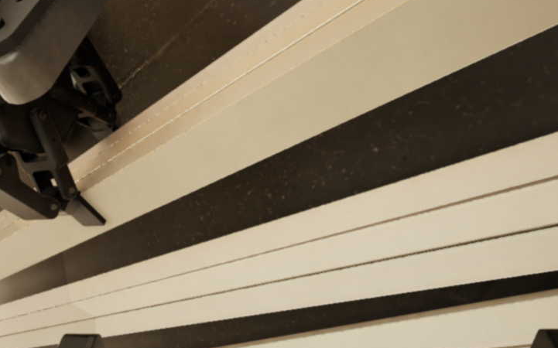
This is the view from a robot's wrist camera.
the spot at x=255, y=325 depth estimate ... 42 centimetres
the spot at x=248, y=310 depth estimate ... 37 centimetres
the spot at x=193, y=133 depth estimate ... 28 centimetres
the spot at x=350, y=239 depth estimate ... 32 centimetres
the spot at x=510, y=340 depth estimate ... 25 centimetres
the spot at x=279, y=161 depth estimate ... 42 centimetres
